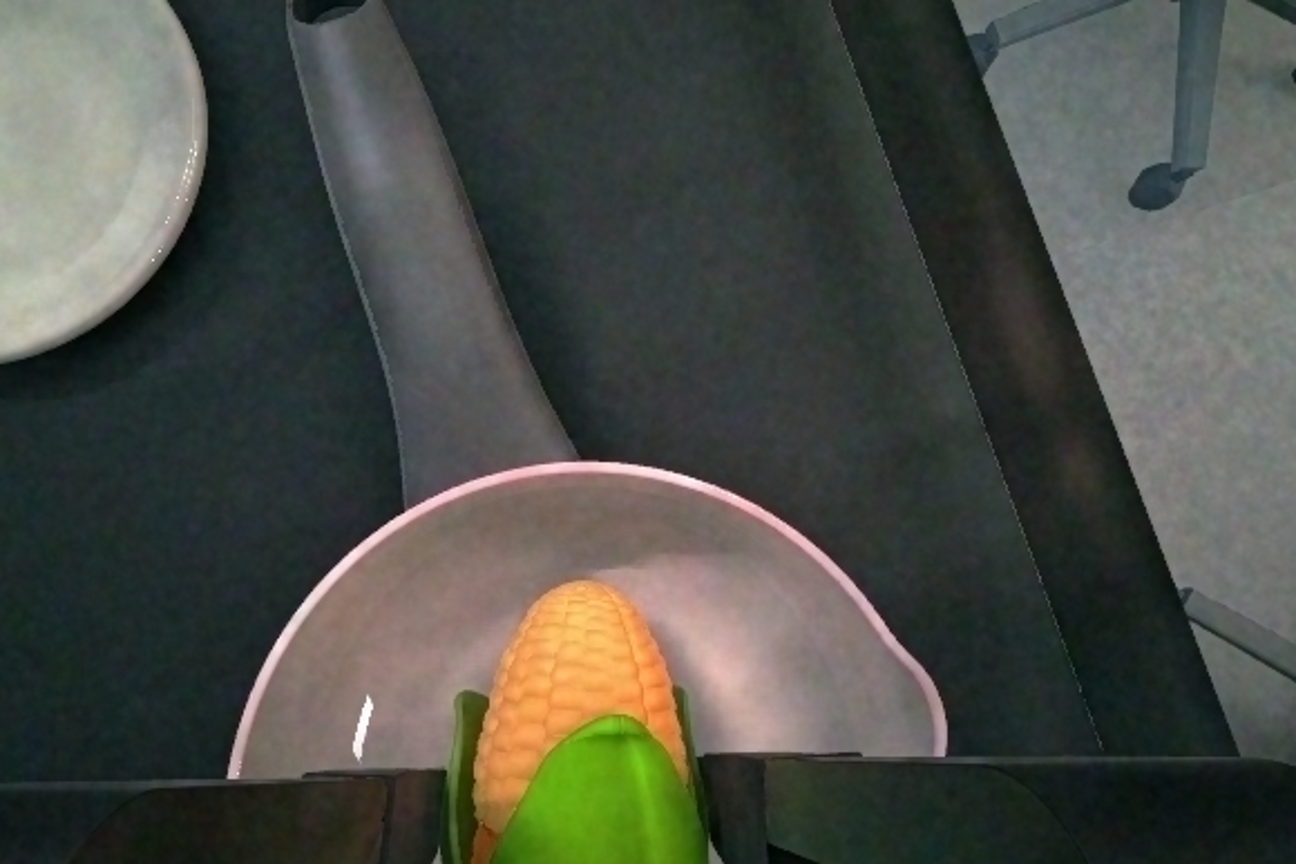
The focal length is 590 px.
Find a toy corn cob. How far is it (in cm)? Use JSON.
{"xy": [528, 856], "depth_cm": 8.0}
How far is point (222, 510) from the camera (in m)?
0.13
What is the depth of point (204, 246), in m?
0.13
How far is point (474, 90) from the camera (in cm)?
13.5
